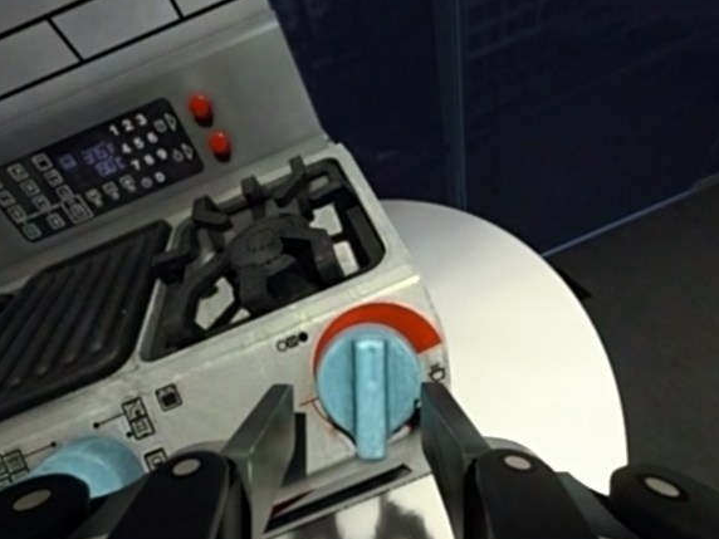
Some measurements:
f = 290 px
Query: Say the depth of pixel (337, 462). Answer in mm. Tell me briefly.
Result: Its depth is about 117 millimeters.
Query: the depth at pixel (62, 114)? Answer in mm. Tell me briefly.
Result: That's 217 millimeters.
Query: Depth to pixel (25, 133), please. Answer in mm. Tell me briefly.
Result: Its depth is about 217 millimeters.
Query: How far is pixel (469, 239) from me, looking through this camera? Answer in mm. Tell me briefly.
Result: It's roughly 624 millimeters from the lens.
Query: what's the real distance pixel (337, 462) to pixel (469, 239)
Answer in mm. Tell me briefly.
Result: Looks like 581 millimeters.
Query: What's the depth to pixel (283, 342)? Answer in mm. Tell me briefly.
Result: Around 116 millimeters.
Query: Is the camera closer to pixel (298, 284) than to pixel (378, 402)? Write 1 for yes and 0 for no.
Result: 0
